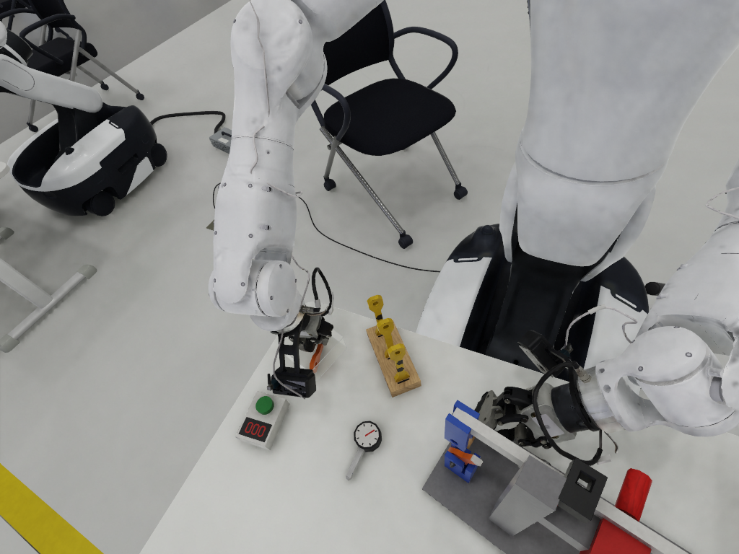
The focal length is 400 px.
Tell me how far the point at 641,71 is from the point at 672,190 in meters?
1.729

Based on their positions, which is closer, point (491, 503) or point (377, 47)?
point (491, 503)

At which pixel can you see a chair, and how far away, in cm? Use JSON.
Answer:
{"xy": [400, 111], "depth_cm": 169.2}

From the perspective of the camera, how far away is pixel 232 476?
2.173ft

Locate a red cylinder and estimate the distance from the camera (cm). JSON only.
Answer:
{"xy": [634, 501], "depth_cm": 38.0}

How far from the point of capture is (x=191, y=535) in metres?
0.618

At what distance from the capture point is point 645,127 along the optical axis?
0.523 m

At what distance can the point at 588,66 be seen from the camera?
488mm

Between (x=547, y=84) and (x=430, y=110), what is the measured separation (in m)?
1.194

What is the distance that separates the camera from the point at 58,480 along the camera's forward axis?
1.379 m

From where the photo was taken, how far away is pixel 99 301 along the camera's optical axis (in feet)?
6.141

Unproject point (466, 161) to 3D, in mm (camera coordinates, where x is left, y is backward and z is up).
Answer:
(-524, -2142, 622)

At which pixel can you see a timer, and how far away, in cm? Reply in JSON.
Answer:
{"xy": [268, 415], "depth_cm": 68.9}

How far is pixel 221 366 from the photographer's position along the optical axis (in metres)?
1.570

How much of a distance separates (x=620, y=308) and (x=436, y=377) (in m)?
0.703

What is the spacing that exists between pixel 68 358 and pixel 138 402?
45.7 centimetres

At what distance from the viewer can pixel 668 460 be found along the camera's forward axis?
586mm

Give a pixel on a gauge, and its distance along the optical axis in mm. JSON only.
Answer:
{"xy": [366, 435], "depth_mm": 651}

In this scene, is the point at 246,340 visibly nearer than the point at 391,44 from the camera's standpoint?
Yes

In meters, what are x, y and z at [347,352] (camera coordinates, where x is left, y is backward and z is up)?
(0.043, -0.770, -0.146)

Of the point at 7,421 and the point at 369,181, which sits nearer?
the point at 7,421
